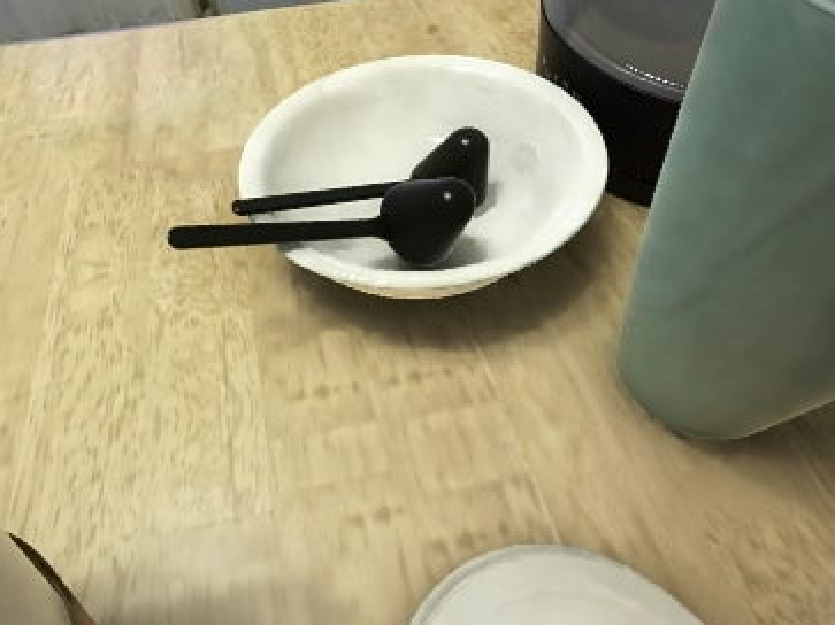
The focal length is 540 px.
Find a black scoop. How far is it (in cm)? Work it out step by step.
Pixel: (438, 219)
Opposite edges: (168, 241), (471, 219)
Span in pixels = √((471 - 168)² + (241 - 219)²) = 304 px
Real span ≈ 10.0 cm
Depth = focal length × real span / span in pixels = 540 × 10.0 / 304 = 17.8 cm
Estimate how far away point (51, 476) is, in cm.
17.7
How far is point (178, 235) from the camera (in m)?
0.16
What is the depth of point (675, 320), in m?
0.14
